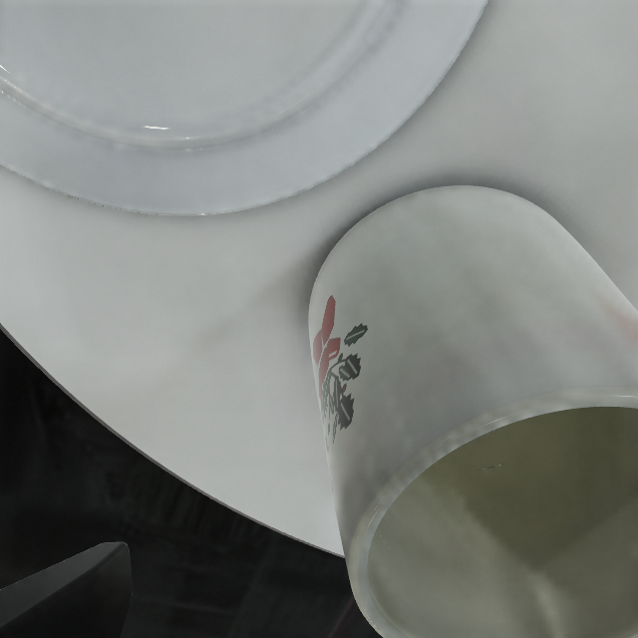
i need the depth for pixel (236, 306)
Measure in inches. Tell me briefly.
Roughly 8.6 inches.
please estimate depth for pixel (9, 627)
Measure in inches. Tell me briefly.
2.8 inches.
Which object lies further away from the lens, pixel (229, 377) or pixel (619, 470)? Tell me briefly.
That would be pixel (229, 377).
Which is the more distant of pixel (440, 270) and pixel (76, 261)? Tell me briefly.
Probably pixel (76, 261).
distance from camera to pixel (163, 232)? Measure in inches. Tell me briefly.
I'd say 8.0 inches.
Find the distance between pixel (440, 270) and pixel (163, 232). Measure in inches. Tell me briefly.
Approximately 3.8 inches.
